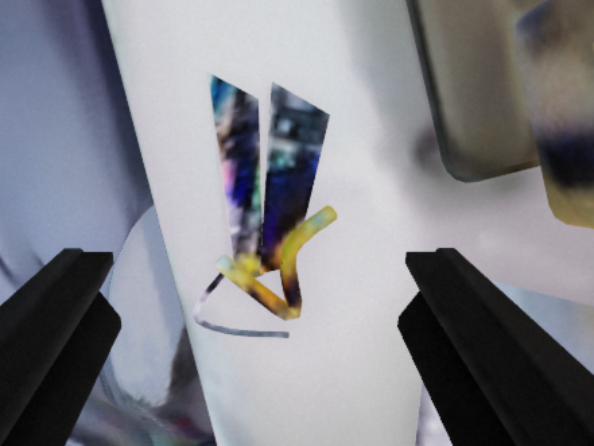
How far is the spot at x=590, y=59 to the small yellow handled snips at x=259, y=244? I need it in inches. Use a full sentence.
The segment joining the spot at x=590, y=59 and the small yellow handled snips at x=259, y=244 has a length of 5.1 in.
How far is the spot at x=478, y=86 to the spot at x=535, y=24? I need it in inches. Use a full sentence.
The segment joining the spot at x=478, y=86 and the spot at x=535, y=24 has a length of 1.1 in.
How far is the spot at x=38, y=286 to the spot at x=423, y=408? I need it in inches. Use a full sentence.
The segment joining the spot at x=38, y=286 and the spot at x=423, y=408 has a length of 6.0 in.
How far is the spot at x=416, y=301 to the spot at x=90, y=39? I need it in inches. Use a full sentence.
The segment joining the spot at x=416, y=301 and the spot at x=90, y=39 has a length of 9.3 in.
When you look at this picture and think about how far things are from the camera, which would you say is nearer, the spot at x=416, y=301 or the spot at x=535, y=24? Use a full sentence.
Between the spot at x=416, y=301 and the spot at x=535, y=24, the one more in the foreground is the spot at x=416, y=301.
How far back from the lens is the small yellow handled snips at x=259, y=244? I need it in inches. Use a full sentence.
The estimated depth of the small yellow handled snips at x=259, y=244 from the camera is 6.8 in.
